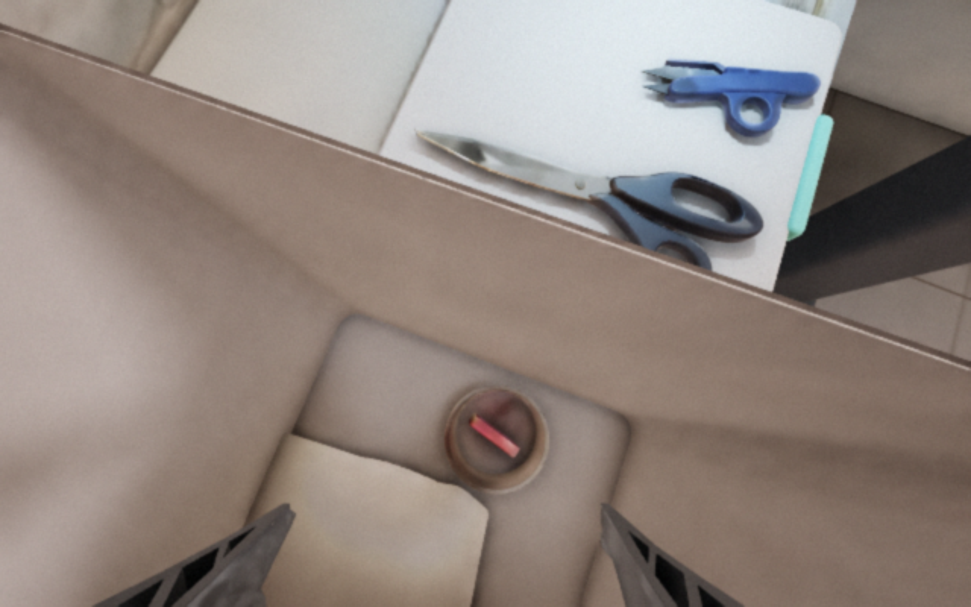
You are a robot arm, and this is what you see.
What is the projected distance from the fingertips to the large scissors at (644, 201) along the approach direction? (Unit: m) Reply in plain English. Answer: The forward distance from the fingertips along the gripper's pointing direction to the large scissors at (644, 201) is 0.195 m.
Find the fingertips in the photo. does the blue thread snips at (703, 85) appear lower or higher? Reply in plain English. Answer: The blue thread snips at (703, 85) is higher in the photo.
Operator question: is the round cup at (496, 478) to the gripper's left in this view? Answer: no
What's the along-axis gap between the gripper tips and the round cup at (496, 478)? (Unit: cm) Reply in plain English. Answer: In the gripper's forward direction, the gap from the tips to the round cup at (496, 478) measures 14.0 cm.
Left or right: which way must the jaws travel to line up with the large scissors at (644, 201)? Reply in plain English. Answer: For alignment with the large scissors at (644, 201), the direction of travel is right.
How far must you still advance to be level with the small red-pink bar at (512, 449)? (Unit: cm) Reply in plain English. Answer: Measured along the approach axis, the fingertips are short of the small red-pink bar at (512, 449) by 14.3 cm.
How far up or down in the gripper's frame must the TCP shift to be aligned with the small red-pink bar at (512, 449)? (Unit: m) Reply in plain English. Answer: The up/down move of the end effector in its own frame that lines it up with the small red-pink bar at (512, 449) is 0.069 m down.
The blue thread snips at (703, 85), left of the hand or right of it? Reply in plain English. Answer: Aligning the TCP with the blue thread snips at (703, 85) requires a shift to the right.
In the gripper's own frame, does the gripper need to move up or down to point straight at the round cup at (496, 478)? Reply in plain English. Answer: In the tool frame, pointing straight at the round cup at (496, 478) requires the gripper to move down.
